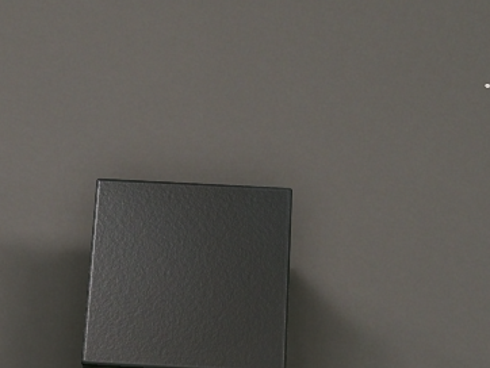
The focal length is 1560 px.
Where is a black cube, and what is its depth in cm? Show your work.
Position in the image: (187, 326)
Opposite edges: (86, 297), (288, 307)
Size in pixels = √((288 − 86)² + (307 − 297)²) = 202 px
Real size ≈ 3.5 cm
Distance = focal length × real size ÷ size in pixels = 1560 × 3.5 ÷ 202 = 27.0 cm
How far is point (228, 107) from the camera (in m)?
0.321
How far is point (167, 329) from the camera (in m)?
0.267
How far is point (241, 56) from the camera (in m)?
0.325
